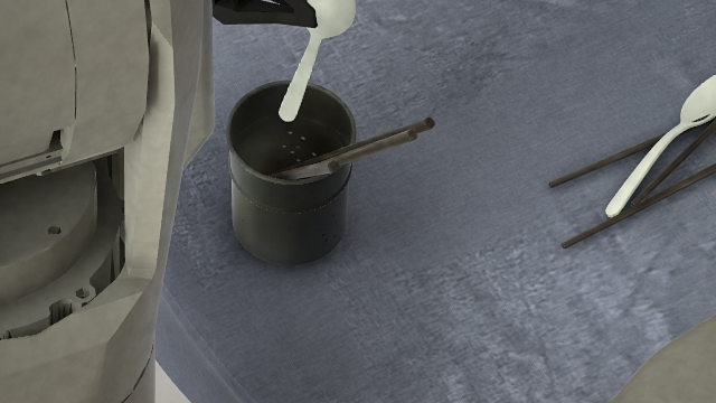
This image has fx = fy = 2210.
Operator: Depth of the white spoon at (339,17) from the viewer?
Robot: It's about 1.27 m away.
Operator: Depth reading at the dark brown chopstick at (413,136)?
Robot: It's roughly 1.27 m from the lens.
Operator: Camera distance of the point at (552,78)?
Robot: It's 1.57 m away.
